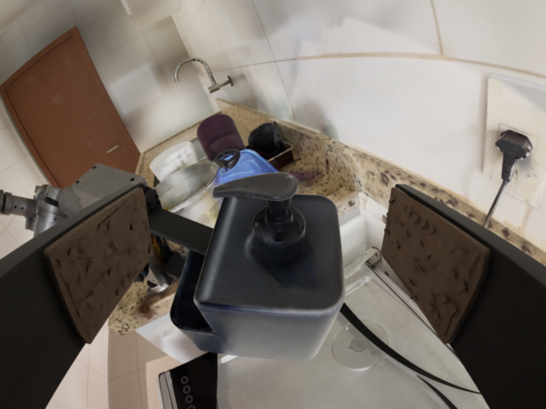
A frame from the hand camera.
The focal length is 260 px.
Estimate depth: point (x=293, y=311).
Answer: Approximately 0.129m.
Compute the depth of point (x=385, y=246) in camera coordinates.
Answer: Approximately 0.083m.
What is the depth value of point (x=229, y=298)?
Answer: Approximately 0.134m.
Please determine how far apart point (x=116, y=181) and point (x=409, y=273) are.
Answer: Approximately 0.258m.
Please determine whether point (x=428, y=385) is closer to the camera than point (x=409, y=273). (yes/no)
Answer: No.
